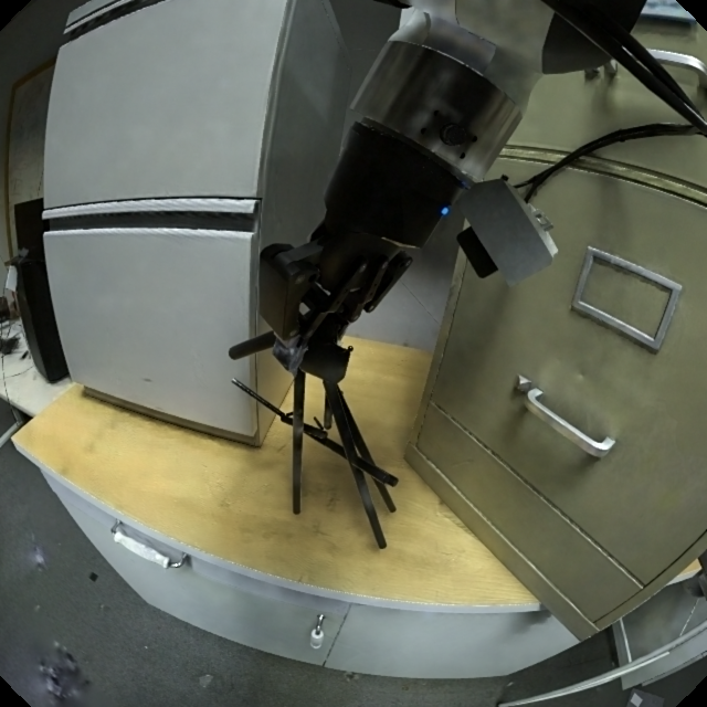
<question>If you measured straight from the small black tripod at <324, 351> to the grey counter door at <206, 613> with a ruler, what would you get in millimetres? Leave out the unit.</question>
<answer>768</answer>
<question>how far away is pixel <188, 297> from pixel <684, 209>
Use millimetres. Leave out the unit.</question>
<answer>482</answer>
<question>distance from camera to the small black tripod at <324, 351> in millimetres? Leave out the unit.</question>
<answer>247</answer>
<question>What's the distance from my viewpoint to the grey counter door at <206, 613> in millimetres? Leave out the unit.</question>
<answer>557</answer>
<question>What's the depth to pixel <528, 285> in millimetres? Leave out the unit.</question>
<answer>277</answer>
